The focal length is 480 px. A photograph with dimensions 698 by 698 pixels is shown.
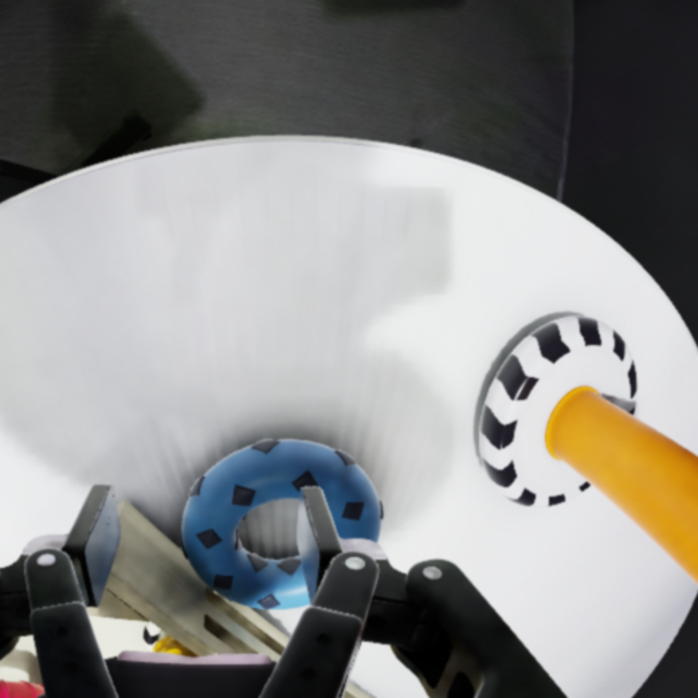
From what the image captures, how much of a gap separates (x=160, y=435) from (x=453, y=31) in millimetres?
1462

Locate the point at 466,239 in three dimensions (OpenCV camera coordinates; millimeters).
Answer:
(56, -50, 218)

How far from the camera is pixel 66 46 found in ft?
3.110

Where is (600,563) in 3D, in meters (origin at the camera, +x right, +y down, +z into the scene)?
(0.201, 0.153, 0.310)

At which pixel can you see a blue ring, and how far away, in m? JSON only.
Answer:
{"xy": [212, 513], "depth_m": 0.191}

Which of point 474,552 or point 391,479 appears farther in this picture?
point 474,552

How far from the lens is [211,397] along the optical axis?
0.680 feet

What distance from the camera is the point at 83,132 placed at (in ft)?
3.364

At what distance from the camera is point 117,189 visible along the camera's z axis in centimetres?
17.5

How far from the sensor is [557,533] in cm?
28.6

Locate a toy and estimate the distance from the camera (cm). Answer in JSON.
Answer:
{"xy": [544, 449], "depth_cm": 22.8}

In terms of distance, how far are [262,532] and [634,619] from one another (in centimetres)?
38.3

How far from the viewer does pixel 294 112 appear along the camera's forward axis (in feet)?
3.800

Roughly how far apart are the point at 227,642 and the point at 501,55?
5.191 feet

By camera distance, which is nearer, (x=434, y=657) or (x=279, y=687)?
(x=279, y=687)

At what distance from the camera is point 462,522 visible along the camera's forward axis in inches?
10.27

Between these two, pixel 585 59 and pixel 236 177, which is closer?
pixel 236 177

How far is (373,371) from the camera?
0.223 meters

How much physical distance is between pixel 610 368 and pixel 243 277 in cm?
18.7
